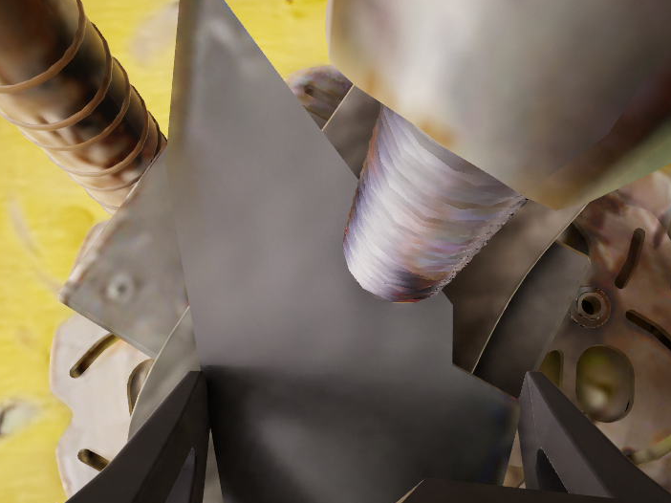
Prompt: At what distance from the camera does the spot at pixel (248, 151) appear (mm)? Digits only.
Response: 130

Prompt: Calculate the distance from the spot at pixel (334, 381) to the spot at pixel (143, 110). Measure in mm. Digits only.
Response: 90

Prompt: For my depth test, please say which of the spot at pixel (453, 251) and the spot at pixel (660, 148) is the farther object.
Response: spot at pixel (453, 251)

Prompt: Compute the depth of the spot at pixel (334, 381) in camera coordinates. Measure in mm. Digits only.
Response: 136

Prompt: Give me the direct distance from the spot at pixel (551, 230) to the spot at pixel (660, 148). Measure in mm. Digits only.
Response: 132

